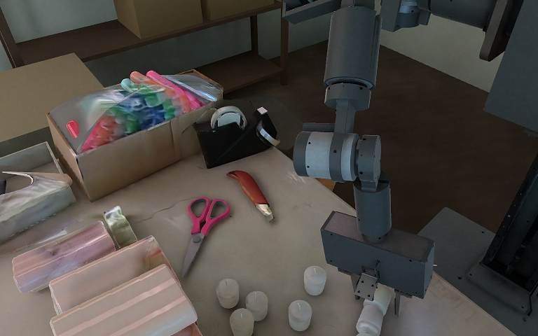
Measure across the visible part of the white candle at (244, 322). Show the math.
Actual span ≈ 3.7 cm
Endpoints: (229, 322), (253, 322)
Span in pixels = 253 - 229 = 24 px
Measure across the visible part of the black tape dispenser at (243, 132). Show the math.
Actual span ≈ 18.5 cm
Endpoints: (199, 146), (273, 124)
Span in pixels = √((273 - 199)² + (146 - 124)²) = 77 px
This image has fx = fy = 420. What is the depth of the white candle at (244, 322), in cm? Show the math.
Distance = focal length · actual span / span in pixels = 420 · 3.7 / 24 = 64.8 cm
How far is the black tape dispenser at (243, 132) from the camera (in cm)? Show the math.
Distance = focal length · actual span / span in pixels = 420 · 18.5 / 77 = 100.9 cm
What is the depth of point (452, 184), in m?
2.035
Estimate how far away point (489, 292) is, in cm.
119.8
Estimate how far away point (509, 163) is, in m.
2.150
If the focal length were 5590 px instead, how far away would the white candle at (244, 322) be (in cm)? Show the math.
Distance = focal length · actual span / span in pixels = 5590 · 3.7 / 24 = 861.8 cm
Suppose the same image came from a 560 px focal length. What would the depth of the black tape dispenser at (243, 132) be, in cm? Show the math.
Distance = focal length · actual span / span in pixels = 560 · 18.5 / 77 = 134.5 cm
